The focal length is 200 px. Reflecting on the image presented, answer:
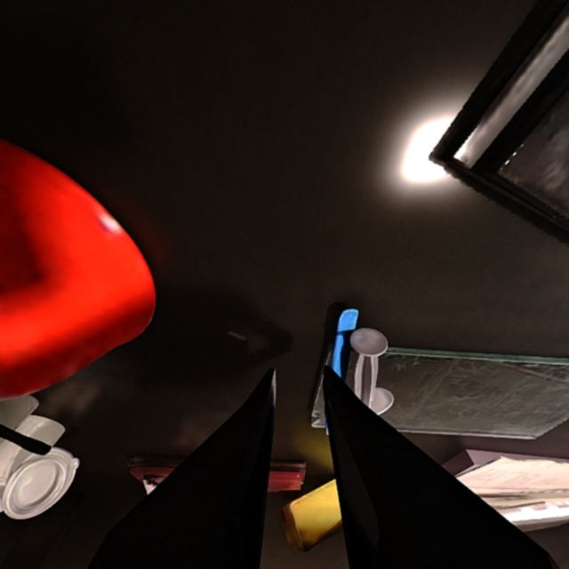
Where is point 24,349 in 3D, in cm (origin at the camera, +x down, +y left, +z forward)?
(2.2, 8.7, 6.8)

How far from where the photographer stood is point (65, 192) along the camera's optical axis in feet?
0.254

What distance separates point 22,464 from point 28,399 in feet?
0.149

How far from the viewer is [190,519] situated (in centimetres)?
3.6

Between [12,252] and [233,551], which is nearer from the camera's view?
[233,551]

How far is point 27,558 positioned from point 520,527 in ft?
2.053

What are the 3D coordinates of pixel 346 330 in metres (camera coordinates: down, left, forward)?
(0.025, -0.034, 0.111)

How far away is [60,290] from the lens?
0.236 ft

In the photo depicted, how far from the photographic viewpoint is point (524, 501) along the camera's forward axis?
8.53 inches

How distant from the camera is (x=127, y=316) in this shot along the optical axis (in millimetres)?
99

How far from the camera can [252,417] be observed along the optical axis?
0.064 metres

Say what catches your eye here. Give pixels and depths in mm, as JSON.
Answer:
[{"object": "black rectangular slab", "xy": [502, 111], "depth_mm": 62}]

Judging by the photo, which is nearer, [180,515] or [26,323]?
[180,515]

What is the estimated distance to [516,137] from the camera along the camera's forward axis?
0.062 metres

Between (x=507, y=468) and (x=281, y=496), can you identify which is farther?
(x=281, y=496)

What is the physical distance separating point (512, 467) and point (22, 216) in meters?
0.359

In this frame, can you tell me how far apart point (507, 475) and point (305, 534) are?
0.204 meters

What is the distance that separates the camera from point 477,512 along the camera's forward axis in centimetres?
3.5
